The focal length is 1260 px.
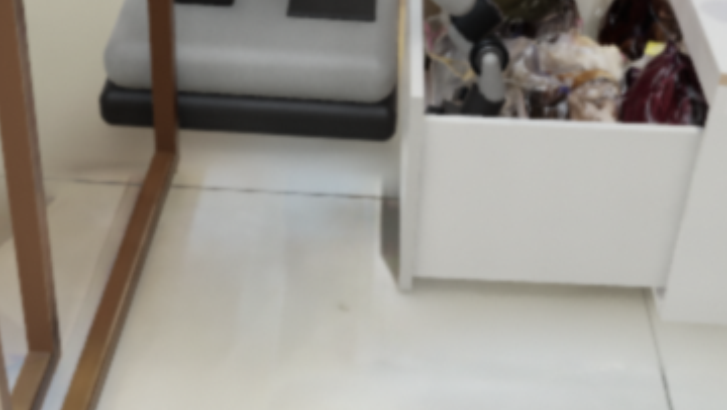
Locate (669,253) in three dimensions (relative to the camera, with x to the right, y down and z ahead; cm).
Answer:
(43.6, 6.9, 180.1)

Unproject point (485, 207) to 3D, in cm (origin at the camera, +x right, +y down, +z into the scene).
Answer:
(17.1, 0.3, 176.3)

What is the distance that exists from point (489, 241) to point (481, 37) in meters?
0.292

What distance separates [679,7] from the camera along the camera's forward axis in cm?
182.0

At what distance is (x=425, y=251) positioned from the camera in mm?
1813

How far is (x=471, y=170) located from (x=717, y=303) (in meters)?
0.415

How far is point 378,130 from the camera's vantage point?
2059 mm

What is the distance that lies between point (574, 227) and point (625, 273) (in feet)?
0.377

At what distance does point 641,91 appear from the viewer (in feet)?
5.960

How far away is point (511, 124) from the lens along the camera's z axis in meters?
1.681

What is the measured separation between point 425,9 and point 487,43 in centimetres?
44.0

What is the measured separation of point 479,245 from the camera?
5.918 feet

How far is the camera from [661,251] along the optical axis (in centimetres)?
179.9

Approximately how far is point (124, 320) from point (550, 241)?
1.985 feet

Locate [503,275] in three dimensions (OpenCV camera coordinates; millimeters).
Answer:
(203, 102, 1835)

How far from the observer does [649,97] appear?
179.7 cm

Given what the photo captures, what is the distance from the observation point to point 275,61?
200.8 centimetres
